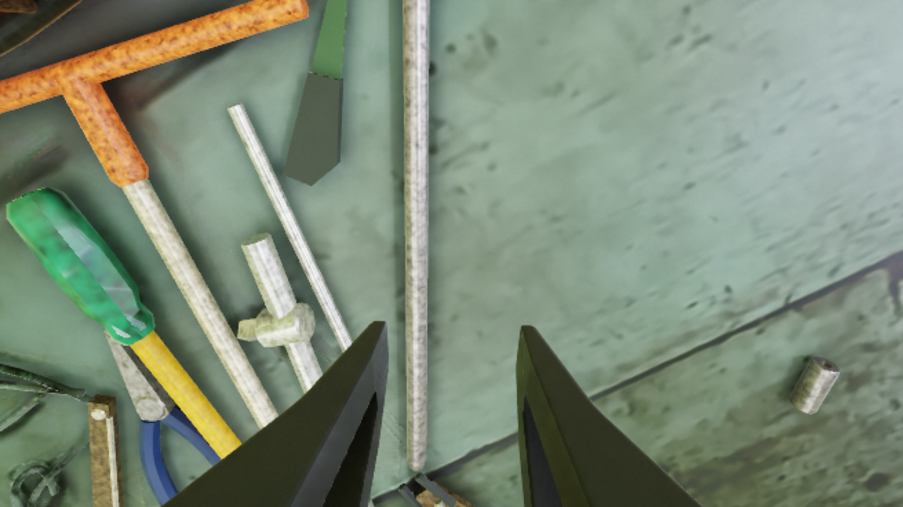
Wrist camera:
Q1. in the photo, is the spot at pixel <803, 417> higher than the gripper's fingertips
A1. No.

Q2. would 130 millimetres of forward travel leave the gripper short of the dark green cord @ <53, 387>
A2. No.

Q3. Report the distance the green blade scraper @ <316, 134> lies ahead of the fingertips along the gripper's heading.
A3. 0.114 metres.

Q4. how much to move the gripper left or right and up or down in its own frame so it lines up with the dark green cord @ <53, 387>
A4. Left: 0.208 metres, then down: 0.121 metres.

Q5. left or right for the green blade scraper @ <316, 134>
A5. Left.

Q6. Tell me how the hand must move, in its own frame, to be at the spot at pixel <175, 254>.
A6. Left: 0.130 metres, then down: 0.046 metres, then forward: 0.098 metres.

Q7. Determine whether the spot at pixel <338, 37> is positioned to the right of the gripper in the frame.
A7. No.

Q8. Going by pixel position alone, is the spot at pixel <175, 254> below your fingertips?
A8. No.

